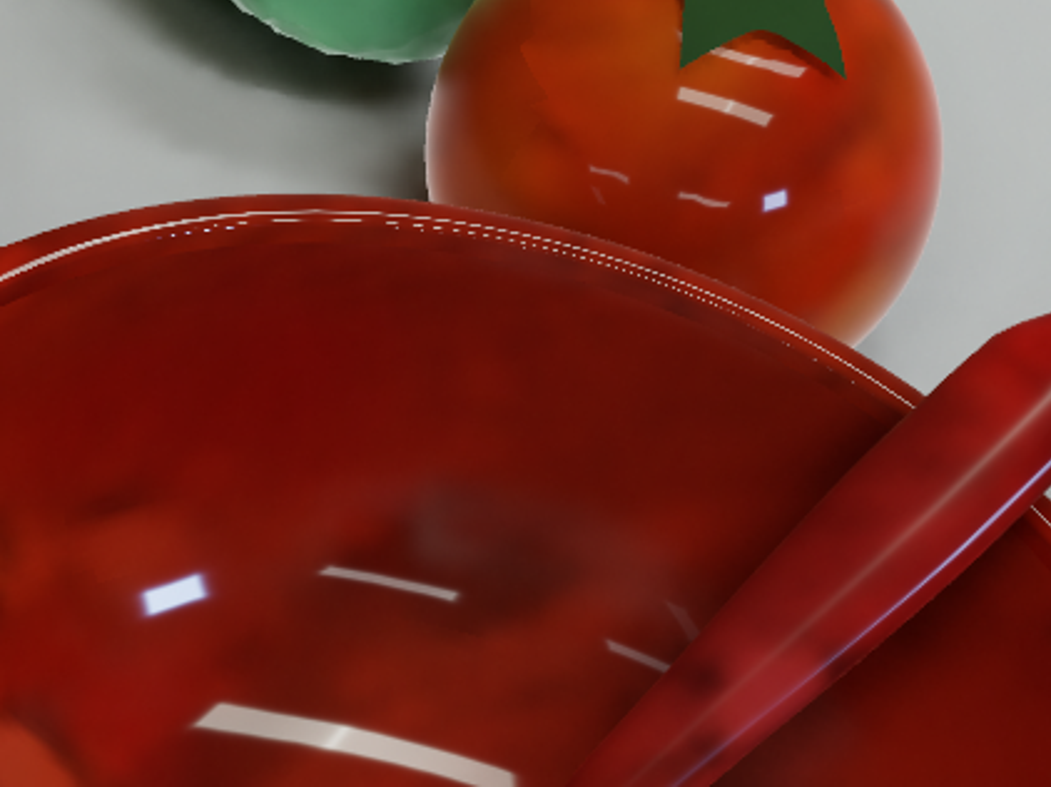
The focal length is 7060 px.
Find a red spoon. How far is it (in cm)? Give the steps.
Pixel: (1044, 377)
Endpoints: (802, 519), (903, 624)
Span in pixels = sqrt((903 - 802)**2 + (624 - 519)**2) = 146 px
True span ~ 1.6 cm
Depth = focal length * true span / span in pixels = 7060 * 1.6 / 146 = 77.4 cm
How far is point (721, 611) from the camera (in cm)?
73.6
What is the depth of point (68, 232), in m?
0.73
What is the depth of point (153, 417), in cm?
74.5
